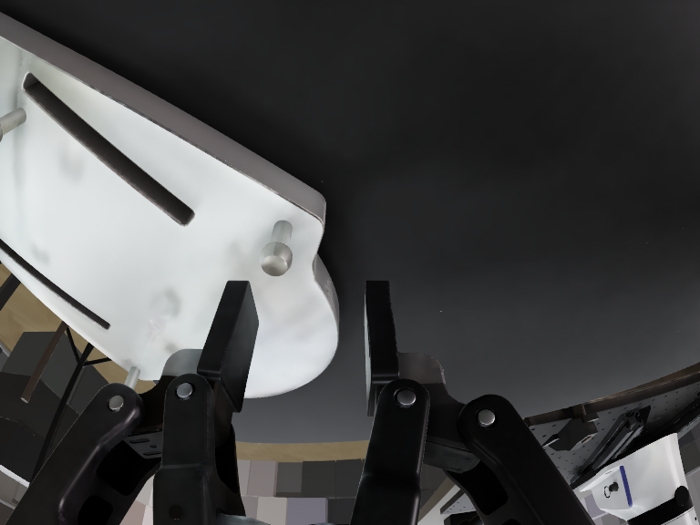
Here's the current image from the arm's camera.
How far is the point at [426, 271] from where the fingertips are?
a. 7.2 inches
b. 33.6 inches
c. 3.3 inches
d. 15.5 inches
c
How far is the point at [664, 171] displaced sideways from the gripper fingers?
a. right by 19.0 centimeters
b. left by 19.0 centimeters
a
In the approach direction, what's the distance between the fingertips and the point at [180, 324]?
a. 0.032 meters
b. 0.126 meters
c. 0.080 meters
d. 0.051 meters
a
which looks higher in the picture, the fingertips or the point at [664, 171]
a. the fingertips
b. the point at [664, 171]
b
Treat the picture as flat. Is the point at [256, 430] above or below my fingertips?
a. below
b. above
a
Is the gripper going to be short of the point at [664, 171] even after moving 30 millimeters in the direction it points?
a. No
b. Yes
b
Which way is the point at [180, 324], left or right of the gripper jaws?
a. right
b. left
b
